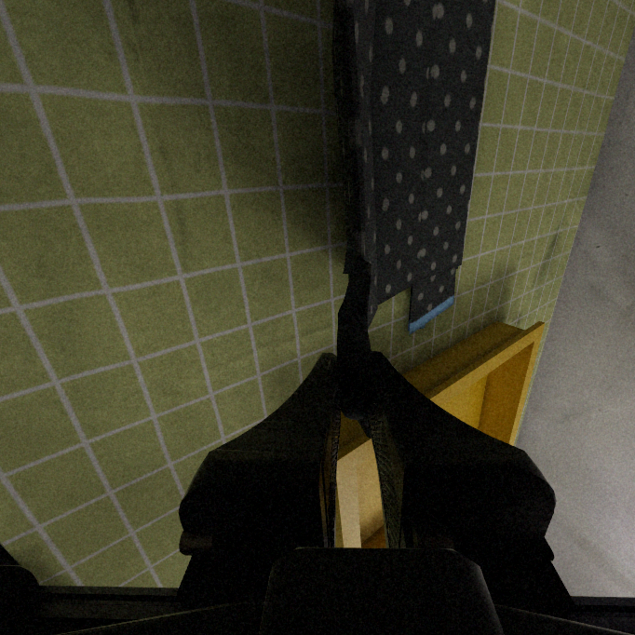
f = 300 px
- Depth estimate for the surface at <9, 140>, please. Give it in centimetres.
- Around 14.0 cm.
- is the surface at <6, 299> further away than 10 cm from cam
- Yes
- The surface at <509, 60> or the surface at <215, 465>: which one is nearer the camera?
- The surface at <215, 465>, by the look of it.
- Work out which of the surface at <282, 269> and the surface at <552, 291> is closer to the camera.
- The closer one is the surface at <282, 269>.
